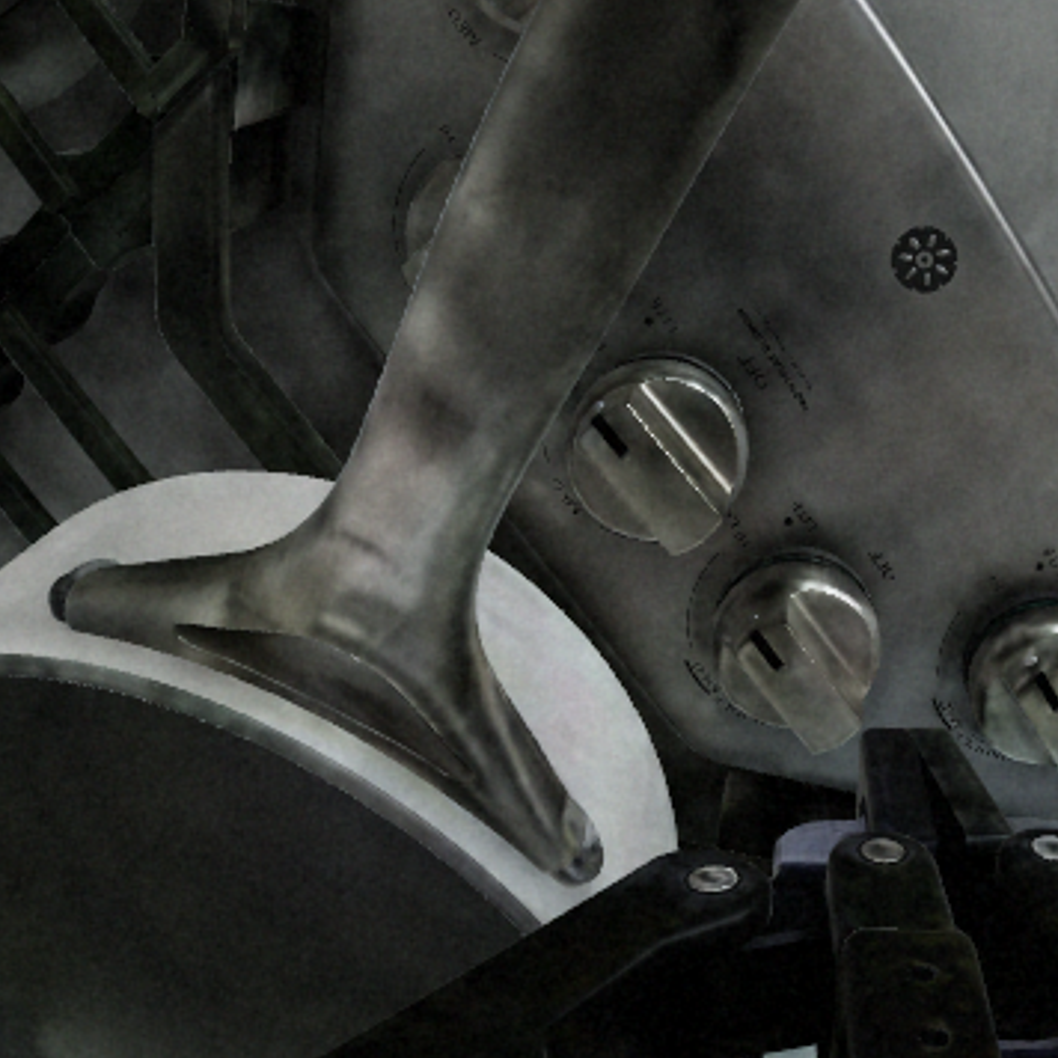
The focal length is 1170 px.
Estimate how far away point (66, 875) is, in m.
0.311
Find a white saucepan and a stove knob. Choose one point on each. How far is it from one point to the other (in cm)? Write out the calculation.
White saucepan: at (298, 693), depth ≈ 17.1 cm
Stove knob: at (685, 456), depth ≈ 25.7 cm
Gap across the image ≈ 7.8 cm
Depth gap = 25.7 - 17.1 = 8.6 cm
Straight-line distance = √(gap across the image² + depth gap²) = √(7.8² + 8.6²) = 11.6 cm
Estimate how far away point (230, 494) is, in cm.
22.4
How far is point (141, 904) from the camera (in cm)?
32.5
